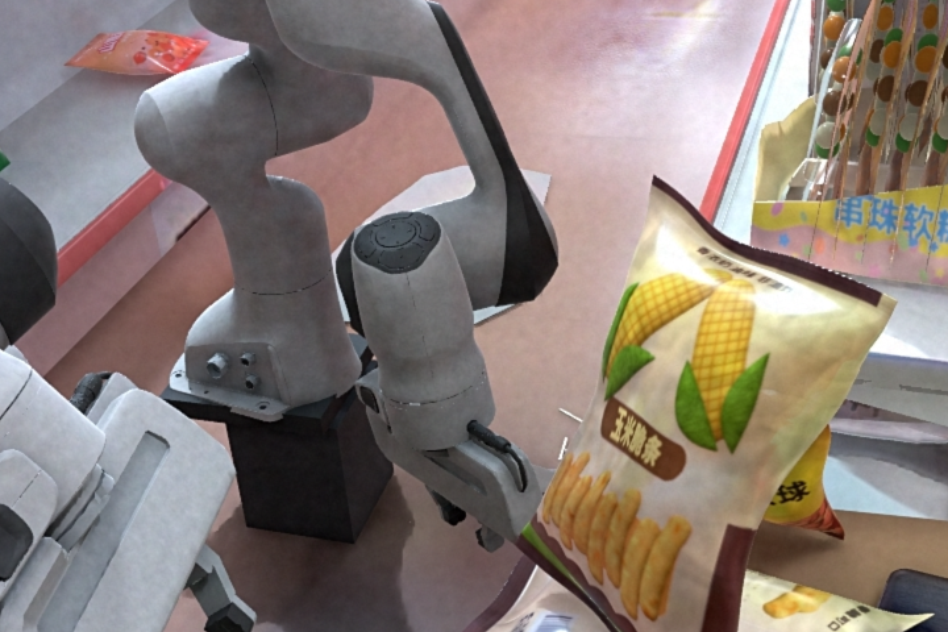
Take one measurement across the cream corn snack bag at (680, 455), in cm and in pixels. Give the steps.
Real span ~ 21.7 cm
Endpoints: (606, 626), (770, 250)
Span in pixels = sqrt((770 - 606)**2 + (626 - 250)**2) = 410 px
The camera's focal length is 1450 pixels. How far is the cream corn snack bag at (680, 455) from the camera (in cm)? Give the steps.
Distance = focal length * real span / span in pixels = 1450 * 21.7 / 410 = 76.7 cm
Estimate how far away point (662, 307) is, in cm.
72.7
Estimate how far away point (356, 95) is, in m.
1.481
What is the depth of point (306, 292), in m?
1.557
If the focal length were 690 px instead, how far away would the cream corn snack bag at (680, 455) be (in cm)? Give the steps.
Distance = focal length * real span / span in pixels = 690 * 21.7 / 410 = 36.5 cm
